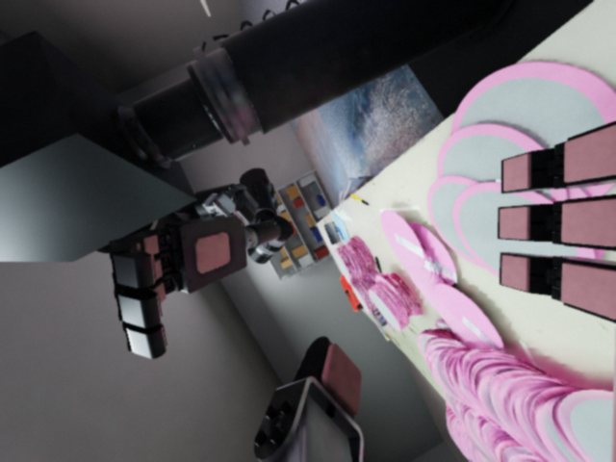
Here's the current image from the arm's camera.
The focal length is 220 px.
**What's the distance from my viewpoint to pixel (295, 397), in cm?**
8.1 cm

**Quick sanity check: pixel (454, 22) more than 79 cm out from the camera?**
nope

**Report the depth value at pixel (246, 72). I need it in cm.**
36.4 cm

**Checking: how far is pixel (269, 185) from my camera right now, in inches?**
31.1 in

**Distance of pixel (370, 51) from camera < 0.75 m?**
yep

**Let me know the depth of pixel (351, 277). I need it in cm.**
98.4 cm

